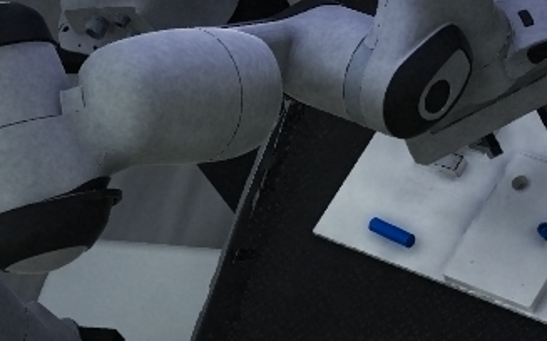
**Looking at this photo, would you say the spot at pixel (x=163, y=99) is nearer to the camera than the spot at pixel (x=283, y=335)?
1. Yes 2. No**
1.

**Find the distance between the spot at pixel (x=9, y=42) and the camera.
1. 3.75 m 2. 1.82 m 3. 0.43 m 4. 0.88 m**
2.

**Can you tell how far the spot at pixel (x=81, y=45) is from the camera?
1. 2.62 m 2. 1.55 m 3. 4.43 m**
1.

**How far off is the spot at pixel (x=91, y=20) from whoever took this picture?
1. 4.26 m 2. 2.57 m**
2.

**Compute the norm of the vector from the spot at pixel (x=420, y=315) to the spot at pixel (x=393, y=39).
1. 0.22 m 2. 0.35 m**
2.

**How far off is the spot at pixel (x=393, y=39) from whoever took this picture?
1. 0.93 m 2. 4.48 m 3. 2.04 m**
3.

**How far is the spot at pixel (x=163, y=99) located from the spot at pixel (x=91, y=20)?
1. 0.78 m 2. 0.39 m**
1.

**Range to the spot at pixel (x=420, y=315)?
1. 2.27 m 2. 1.37 m**
1.

